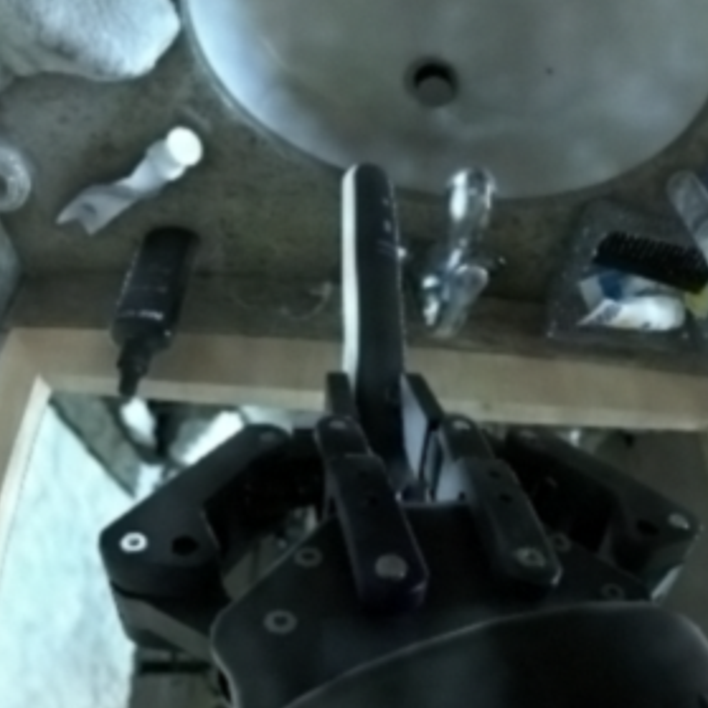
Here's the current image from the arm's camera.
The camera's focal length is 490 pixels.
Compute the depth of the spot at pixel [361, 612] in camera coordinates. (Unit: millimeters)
72 mm
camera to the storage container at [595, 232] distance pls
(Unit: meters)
0.380 m
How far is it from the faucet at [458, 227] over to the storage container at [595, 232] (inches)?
5.4 in
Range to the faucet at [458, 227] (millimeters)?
340 mm
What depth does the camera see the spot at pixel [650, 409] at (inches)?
17.7 in
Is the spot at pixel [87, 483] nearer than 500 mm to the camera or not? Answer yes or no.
yes
